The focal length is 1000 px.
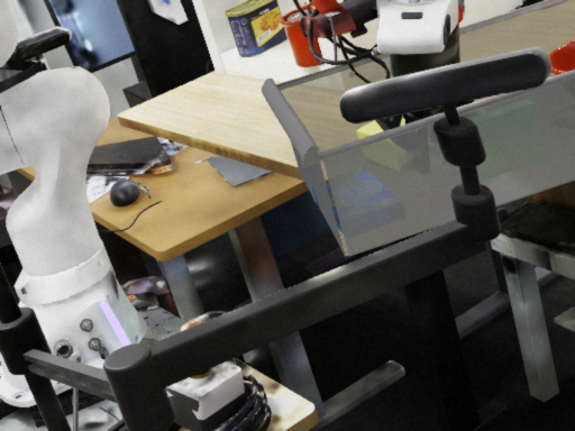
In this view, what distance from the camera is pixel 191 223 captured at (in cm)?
204.8

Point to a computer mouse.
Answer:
[131,192]

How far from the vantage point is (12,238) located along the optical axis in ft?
4.317

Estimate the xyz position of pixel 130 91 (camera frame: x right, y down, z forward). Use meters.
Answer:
(-0.451, -0.357, 2.870)

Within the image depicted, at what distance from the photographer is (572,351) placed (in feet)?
8.293

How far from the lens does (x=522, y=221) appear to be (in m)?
2.210

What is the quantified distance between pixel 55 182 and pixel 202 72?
89.0 cm

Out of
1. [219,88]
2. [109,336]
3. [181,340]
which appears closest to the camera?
[181,340]

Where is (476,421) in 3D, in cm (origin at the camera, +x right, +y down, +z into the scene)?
(44.0, 47.9, 231.5)

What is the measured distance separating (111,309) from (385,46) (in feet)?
1.907

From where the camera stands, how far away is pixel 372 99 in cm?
82.8

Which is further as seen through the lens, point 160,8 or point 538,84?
point 160,8

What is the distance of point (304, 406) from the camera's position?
122.1cm

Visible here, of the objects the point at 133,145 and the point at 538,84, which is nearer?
the point at 538,84

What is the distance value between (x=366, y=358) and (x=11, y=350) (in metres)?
1.859

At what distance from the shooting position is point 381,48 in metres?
0.963

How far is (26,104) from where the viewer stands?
4.078 ft

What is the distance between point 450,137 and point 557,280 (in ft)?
7.072
